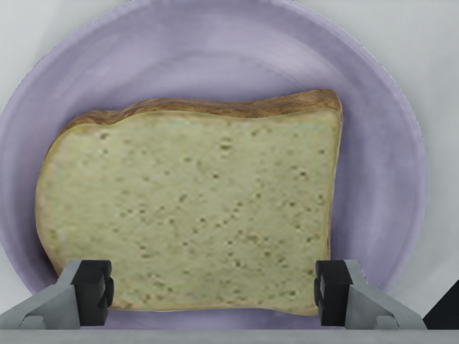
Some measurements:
Prompt: For a straight-on approach to pixel [437, 273], what lateral and vertical repositioning does the gripper need first, in centimeters?
Response: 12.5 cm to the right and 5.7 cm down to line up with pixel [437, 273].

Prompt: From the fingertips, how would one move along the gripper's axes to arrive at pixel [217, 40], in centimeters?
Response: Travel 0.0 cm to the right, 7.5 cm up and 6.9 cm forward.

Prompt: Looking at this wrist-camera photo, should the end effector go up or down to be pointed right at pixel [419, 140]?
Response: Up, in its own frame.

Prompt: What is the lateral distance, with direction, from the gripper tips to pixel [419, 140], in centimeters?
Response: Maybe 8.8 cm to the right.

Prompt: Would pixel [419, 140] remain out ahead of the end effector after it moves 8 cm forward?
Response: No.

